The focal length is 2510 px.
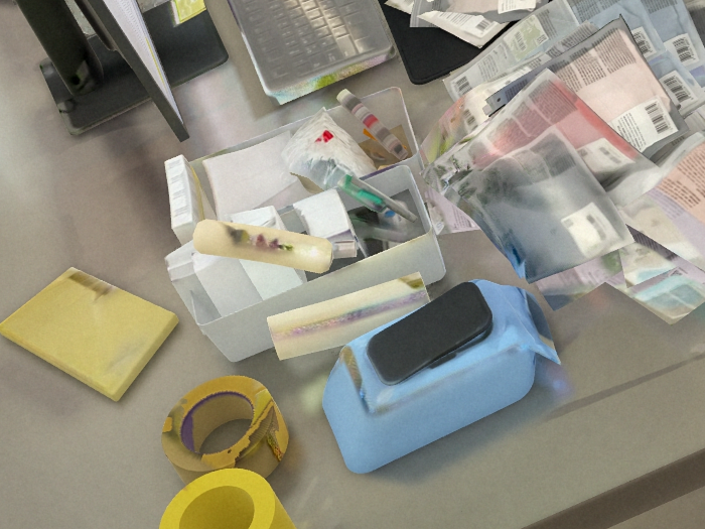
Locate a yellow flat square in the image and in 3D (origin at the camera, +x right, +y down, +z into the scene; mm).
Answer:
[98,326], at (-276, 68, 2720)

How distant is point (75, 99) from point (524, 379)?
2.659 ft

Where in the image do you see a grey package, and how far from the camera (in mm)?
(472, 34), 2829 mm

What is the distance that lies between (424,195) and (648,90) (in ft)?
0.881

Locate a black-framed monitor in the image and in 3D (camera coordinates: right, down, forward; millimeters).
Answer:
(106,64), at (-298, -241, 3032)

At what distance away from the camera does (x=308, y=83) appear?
285.3cm

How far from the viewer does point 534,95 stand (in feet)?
8.587

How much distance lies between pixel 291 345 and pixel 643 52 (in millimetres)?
494

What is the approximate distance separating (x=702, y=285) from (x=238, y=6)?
0.779 meters

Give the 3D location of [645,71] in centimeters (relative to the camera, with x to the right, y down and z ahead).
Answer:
(30.4, -20.1, 260.2)

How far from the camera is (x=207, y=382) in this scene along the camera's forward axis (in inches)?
100.81

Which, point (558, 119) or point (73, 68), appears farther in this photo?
point (73, 68)

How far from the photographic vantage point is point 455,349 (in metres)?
2.455

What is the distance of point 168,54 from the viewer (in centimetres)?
300.3

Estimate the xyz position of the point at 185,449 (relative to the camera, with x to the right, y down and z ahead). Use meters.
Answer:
(-0.167, 0.185, 2.508)

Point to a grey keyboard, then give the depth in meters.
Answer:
(313, 5), 2.939 meters

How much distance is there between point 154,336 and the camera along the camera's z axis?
8.793 feet

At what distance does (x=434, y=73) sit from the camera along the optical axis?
2818 mm

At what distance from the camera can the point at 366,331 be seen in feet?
8.314

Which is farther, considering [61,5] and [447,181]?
[61,5]

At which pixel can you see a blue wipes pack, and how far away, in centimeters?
(476,358), 243.8 centimeters

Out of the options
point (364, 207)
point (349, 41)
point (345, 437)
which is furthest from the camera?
point (349, 41)
